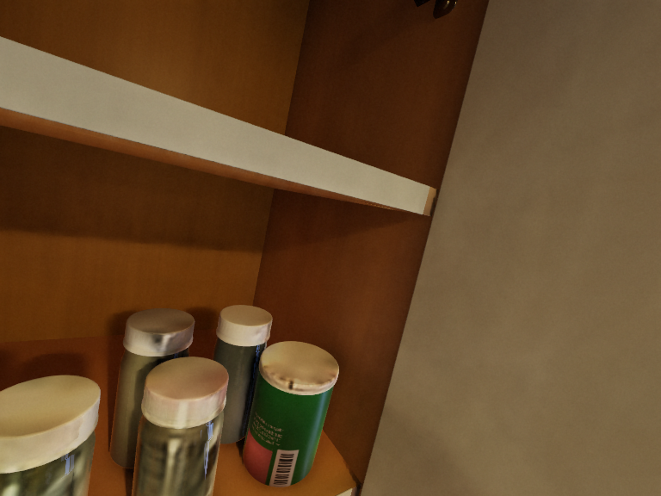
Q: Going by depth from the camera, is pixel (608, 164) the nearer one relative to pixel (409, 60)? True or false?
A: true
Q: Going by depth from the camera, is pixel (343, 356) the nearer one relative to pixel (214, 236)? True or false?
A: true
Q: Going by depth from the camera, is pixel (423, 321) the nearer one relative to pixel (516, 465)? True or false?
A: false
Q: Is pixel (368, 394) less than 100 millimetres from the camera? True or false?
A: false
Q: How far is pixel (214, 236) from pixel (409, 60) (millimeters)? Digits only.
A: 305
